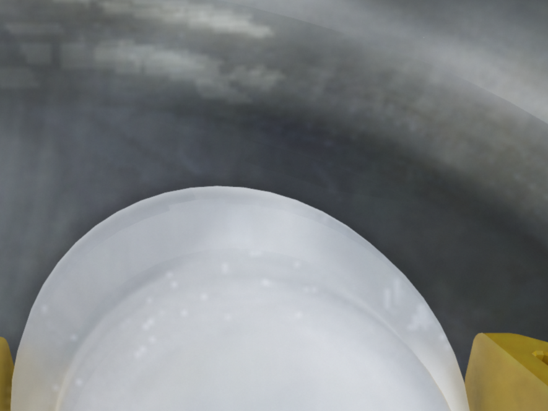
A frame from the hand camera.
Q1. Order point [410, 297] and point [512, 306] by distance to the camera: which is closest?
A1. point [410, 297]

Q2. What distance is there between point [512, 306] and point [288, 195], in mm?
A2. roughly 53 millimetres

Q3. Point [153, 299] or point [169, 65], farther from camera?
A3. point [169, 65]

